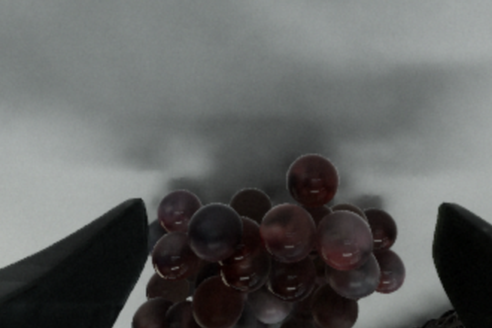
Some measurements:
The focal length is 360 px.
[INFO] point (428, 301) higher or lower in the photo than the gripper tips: lower
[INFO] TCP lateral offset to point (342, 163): 21 mm right
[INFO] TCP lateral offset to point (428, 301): 98 mm right
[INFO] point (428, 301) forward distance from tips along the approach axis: 86 mm
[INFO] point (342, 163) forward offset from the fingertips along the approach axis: 30 mm
